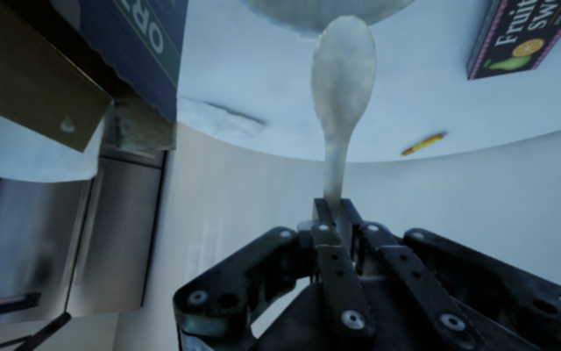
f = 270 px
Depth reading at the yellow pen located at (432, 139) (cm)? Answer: 52.2cm
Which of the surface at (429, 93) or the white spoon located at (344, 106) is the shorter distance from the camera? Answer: The white spoon located at (344, 106)
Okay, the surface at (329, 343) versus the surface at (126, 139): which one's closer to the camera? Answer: The surface at (329, 343)
